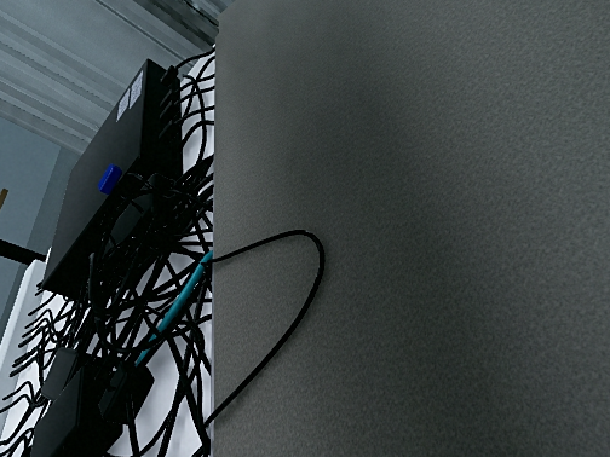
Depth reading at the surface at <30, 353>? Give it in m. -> 0.803 m
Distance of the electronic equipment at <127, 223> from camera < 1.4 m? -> yep
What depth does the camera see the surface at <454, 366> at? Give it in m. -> 0.224 m
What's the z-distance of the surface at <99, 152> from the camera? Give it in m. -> 0.764 m
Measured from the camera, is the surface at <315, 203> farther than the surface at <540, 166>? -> yep
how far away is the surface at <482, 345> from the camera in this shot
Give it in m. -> 0.219 m
